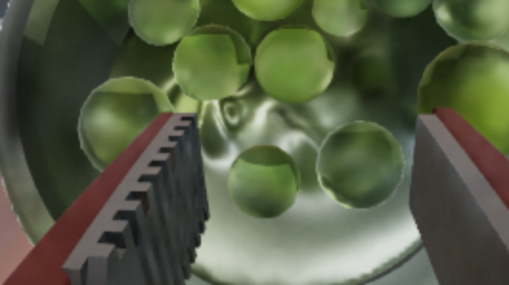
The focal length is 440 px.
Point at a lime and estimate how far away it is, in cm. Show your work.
Pixel: (284, 58)
Edges: (254, 64), (334, 64)
Size in pixels = 334 − 254 = 80 px
Actual size ≈ 2.3 cm
Depth = focal length × actual size / size in pixels = 440 × 2.3 / 80 = 12.6 cm
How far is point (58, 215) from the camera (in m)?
0.082
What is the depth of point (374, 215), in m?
0.123
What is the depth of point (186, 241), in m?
0.063
